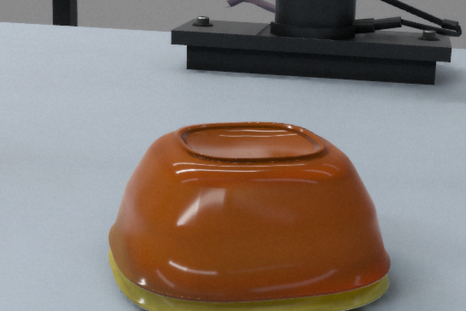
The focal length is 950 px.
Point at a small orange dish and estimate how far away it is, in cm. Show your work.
Location: (177, 238)
Opposite edges: (116, 219), (373, 203)
Size in the image = √((373 - 116)² + (219 - 203)²) = 257 px
Physical size ≈ 8.9 cm
Depth = focal length · physical size / size in the image = 950 · 8.9 / 257 = 32.9 cm
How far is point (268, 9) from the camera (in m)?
0.87
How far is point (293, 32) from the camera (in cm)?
70.8
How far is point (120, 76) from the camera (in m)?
0.69
